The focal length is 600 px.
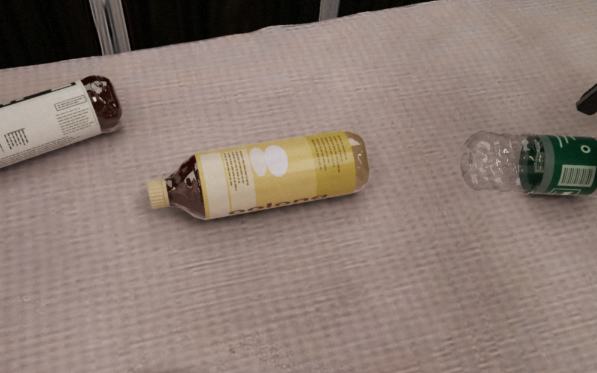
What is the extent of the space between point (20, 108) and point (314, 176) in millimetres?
284

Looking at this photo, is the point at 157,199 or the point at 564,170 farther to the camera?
the point at 564,170

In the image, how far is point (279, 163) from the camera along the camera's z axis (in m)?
0.536

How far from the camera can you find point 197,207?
0.529 m

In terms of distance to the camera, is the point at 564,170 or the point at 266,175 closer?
the point at 266,175

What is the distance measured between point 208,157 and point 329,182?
4.40 inches

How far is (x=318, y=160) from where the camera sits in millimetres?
543

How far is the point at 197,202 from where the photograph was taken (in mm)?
526

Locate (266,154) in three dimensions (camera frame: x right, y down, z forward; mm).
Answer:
(-29, -29, 539)

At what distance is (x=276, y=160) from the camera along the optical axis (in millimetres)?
537

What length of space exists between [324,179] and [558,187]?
229mm

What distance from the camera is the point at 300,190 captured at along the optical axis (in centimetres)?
54.5

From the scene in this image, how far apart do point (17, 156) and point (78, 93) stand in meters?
0.082

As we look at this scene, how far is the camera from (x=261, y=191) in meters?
0.534

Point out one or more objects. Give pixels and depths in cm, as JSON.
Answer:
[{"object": "dark brown bottle", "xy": [75, 104], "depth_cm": 57.3}, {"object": "clear water bottle", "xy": [494, 171], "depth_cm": 56.6}]

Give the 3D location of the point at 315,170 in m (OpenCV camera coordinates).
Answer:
(0.016, -0.014, 0.542)

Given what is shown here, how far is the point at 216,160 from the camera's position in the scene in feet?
1.741
